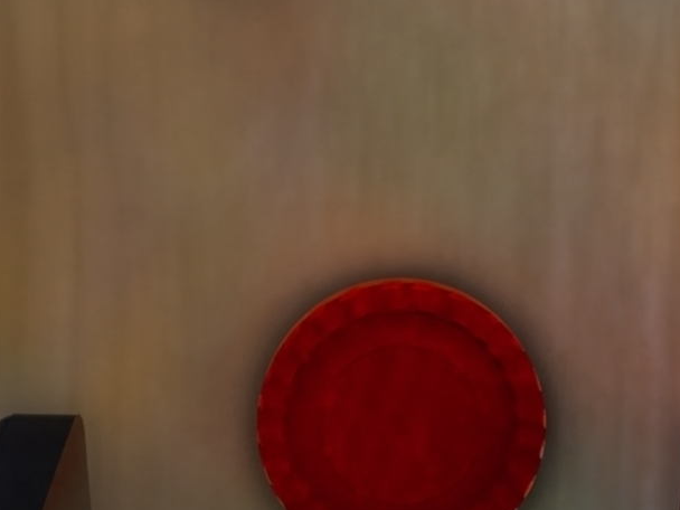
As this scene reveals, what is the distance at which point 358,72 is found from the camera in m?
0.155

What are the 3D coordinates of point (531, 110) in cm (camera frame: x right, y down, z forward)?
(2.2, -1.6, 15.5)

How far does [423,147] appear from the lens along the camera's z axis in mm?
155

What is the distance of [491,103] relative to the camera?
0.155 m

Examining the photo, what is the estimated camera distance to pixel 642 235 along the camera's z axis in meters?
0.156

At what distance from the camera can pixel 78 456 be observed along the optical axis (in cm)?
11.8

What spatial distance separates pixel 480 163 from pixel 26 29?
5.3cm

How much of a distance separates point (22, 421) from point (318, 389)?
4.5 cm

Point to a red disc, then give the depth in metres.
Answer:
(421, 423), 0.154 metres

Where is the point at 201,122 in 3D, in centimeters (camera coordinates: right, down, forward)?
(-1.6, -1.5, 15.5)

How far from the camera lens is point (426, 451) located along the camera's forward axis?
0.154 meters

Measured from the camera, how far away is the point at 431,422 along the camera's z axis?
15.4 cm

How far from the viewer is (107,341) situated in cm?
15.8
